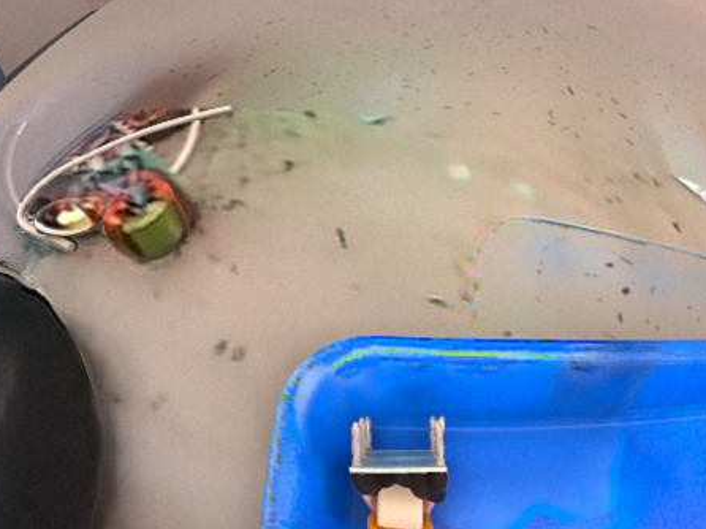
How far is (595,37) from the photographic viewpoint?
1.089ft

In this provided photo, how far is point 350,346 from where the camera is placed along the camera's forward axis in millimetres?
129

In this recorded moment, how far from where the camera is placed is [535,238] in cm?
18.7

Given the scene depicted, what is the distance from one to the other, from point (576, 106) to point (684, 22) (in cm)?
40.0

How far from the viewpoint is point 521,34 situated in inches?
12.99

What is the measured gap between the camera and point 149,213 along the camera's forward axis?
7.36 inches

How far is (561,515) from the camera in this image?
0.366 feet

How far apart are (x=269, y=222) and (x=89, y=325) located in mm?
107

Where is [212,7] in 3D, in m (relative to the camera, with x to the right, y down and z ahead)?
(-0.186, -0.327, 0.459)

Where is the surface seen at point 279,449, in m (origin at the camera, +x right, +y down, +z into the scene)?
(-0.022, 0.051, 0.112)

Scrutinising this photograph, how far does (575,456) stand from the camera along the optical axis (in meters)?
0.123

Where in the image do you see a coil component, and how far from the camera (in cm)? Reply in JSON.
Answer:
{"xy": [404, 499], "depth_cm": 10.2}

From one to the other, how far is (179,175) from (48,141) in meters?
0.198

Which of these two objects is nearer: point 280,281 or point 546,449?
point 546,449

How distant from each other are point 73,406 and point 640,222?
0.276m

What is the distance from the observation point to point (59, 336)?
0.503 ft

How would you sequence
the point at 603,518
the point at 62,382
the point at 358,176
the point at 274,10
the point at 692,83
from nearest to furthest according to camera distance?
1. the point at 603,518
2. the point at 62,382
3. the point at 358,176
4. the point at 692,83
5. the point at 274,10

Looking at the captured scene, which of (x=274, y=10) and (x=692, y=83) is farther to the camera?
(x=274, y=10)
